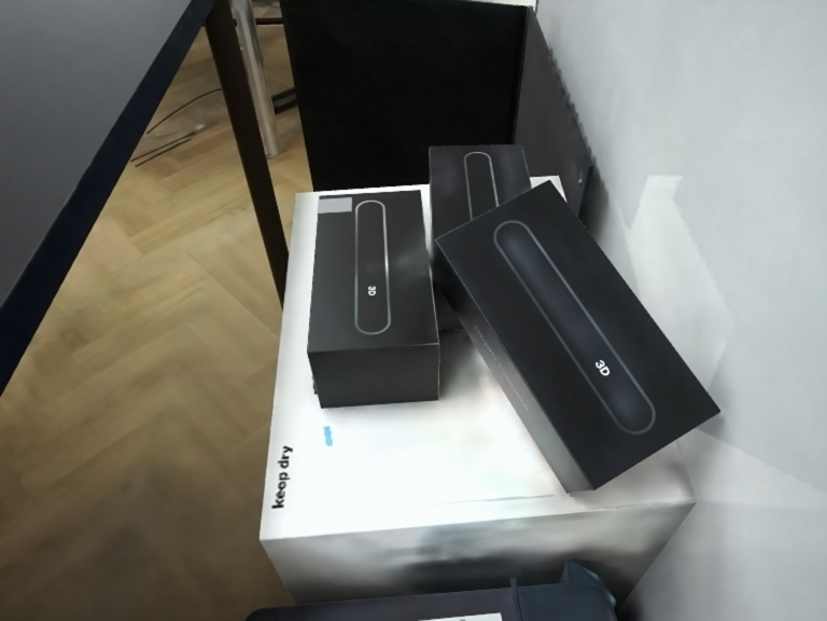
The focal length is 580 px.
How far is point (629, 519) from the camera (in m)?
0.44
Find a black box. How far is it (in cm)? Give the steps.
Pixel: (384, 291)
Edges: (311, 302), (433, 295)
Size in pixels = sqrt((433 - 311)^2 + (302 - 295)^2) = 122 px
Actual size ≈ 10.0 cm
Depth = focal length * actual size / size in pixels = 580 * 10.0 / 122 = 47.5 cm
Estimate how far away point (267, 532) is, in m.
0.42
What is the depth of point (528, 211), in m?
0.43
